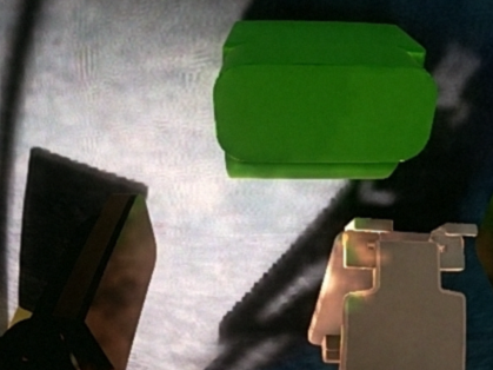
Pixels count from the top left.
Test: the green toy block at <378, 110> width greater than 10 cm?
No.
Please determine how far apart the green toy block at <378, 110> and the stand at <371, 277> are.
About 14.0 cm.
